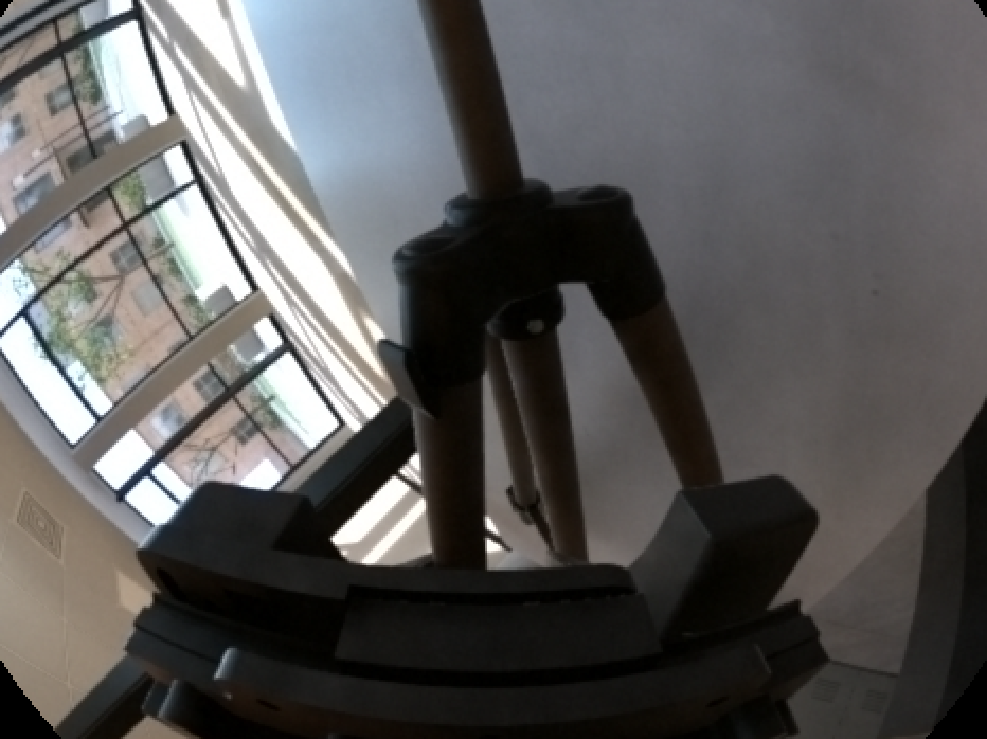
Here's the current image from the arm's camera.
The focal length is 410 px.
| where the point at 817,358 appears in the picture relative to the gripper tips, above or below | Above. |
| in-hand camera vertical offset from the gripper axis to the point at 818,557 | Down 6 cm. |
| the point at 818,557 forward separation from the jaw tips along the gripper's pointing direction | 1 cm. |
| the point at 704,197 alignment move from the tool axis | Right 7 cm, up 13 cm. |
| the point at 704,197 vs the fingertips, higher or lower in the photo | Higher. |
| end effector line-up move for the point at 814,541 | Right 20 cm, down 4 cm. |
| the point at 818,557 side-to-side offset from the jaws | Right 21 cm. |
